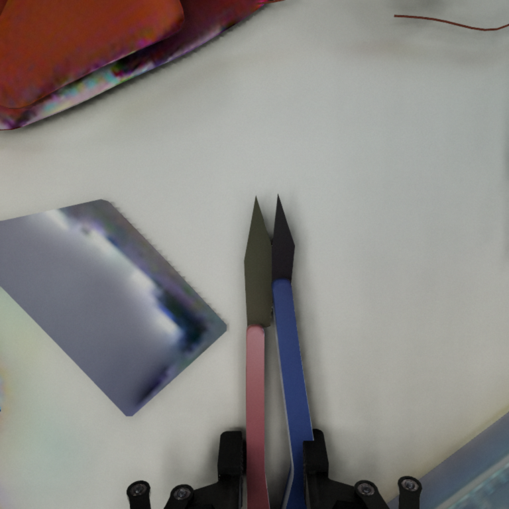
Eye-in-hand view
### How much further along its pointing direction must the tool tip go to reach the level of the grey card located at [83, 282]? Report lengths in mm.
Roughly 23 mm

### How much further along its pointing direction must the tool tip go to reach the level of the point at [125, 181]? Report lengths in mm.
Roughly 38 mm

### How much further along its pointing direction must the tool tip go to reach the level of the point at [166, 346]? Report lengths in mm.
Roughly 15 mm

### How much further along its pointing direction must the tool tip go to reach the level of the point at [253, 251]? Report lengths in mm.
Roughly 24 mm

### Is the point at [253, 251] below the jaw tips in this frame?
No

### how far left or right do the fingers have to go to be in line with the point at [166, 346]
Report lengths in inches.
1.6 in left

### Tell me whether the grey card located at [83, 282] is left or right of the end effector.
Left

